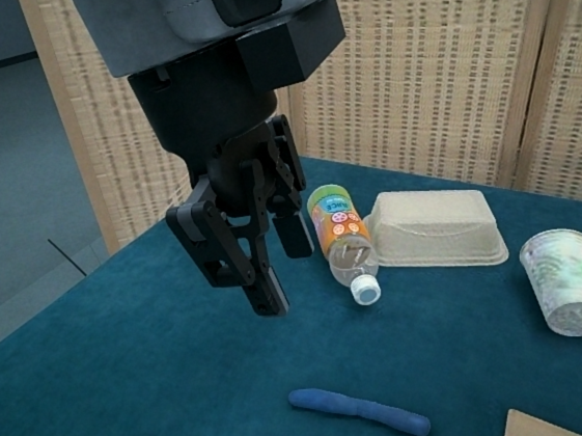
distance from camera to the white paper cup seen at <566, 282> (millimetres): 439
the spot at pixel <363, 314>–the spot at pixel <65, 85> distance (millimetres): 780
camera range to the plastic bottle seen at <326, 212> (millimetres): 581
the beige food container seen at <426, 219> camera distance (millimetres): 560
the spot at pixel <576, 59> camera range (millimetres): 796
